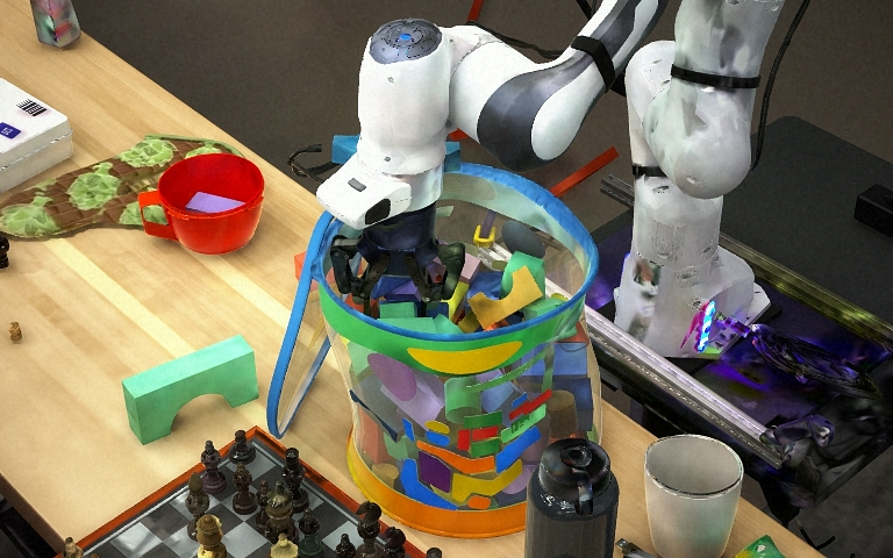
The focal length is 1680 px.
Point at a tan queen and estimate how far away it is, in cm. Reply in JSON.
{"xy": [206, 529], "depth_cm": 166.8}
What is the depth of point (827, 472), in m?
2.075
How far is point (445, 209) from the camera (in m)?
1.914
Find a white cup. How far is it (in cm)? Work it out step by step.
Location: (707, 483)
Endpoints: (645, 496), (739, 496)
Apparent size = 739 − 645 = 94 px
Physical size ≈ 9.6 cm
Depth = focal length × physical size / apparent size = 1680 × 9.6 / 94 = 171.6 cm
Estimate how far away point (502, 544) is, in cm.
180.9
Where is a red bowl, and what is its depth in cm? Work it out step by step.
Location: (240, 223)
Endpoints: (138, 204), (262, 204)
Apparent size = 262 − 138 = 124 px
Physical size ≈ 16.0 cm
Depth = focal length × physical size / apparent size = 1680 × 16.0 / 124 = 216.8 cm
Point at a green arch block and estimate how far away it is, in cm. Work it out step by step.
Location: (212, 372)
Endpoints: (128, 414), (254, 362)
Apparent size = √((254 − 128)² + (414 − 362)²) = 136 px
Physical size ≈ 15.6 cm
Depth = focal length × physical size / apparent size = 1680 × 15.6 / 136 = 192.7 cm
